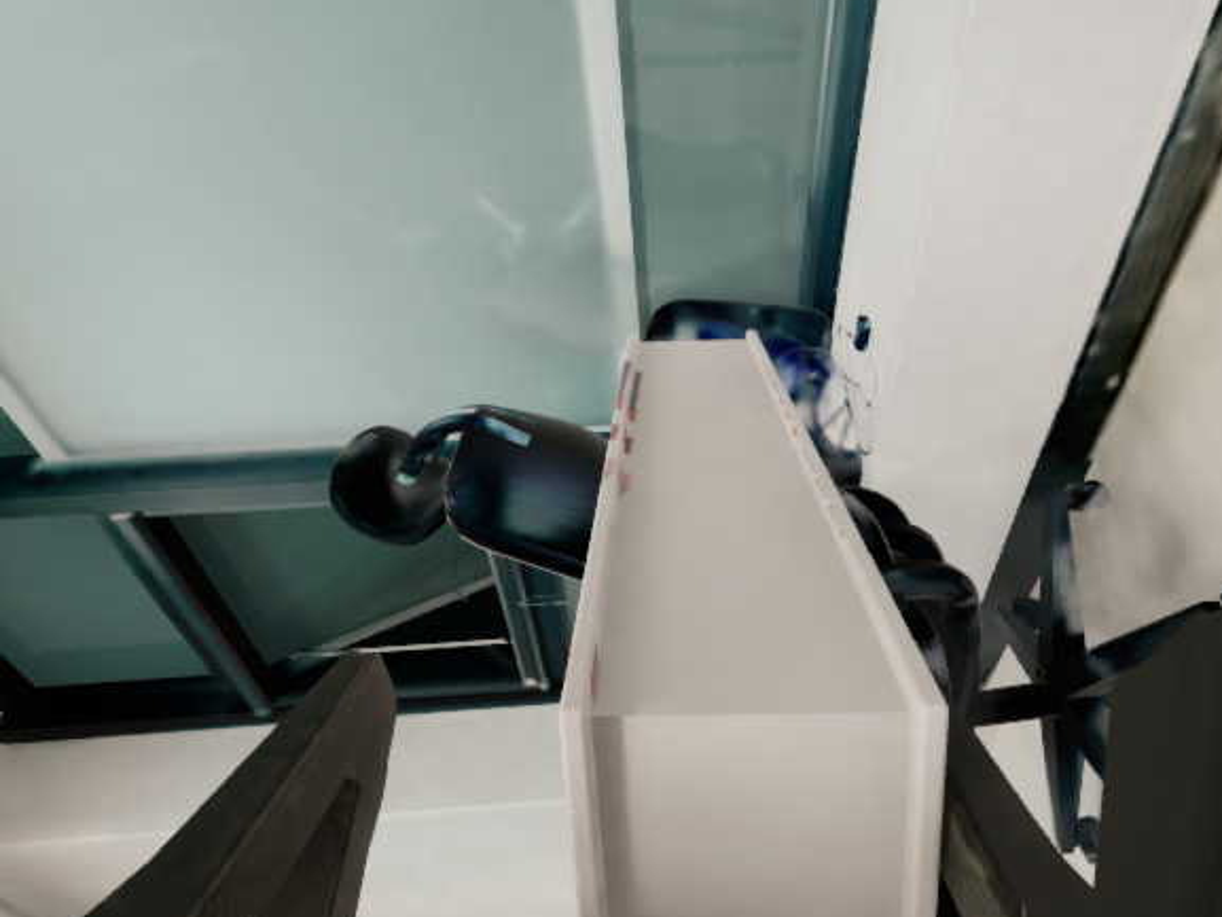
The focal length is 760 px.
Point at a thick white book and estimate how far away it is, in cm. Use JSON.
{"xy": [812, 685], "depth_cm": 8.4}
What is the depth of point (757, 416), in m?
0.17
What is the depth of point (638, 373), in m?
0.20
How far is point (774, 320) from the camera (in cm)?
141.5
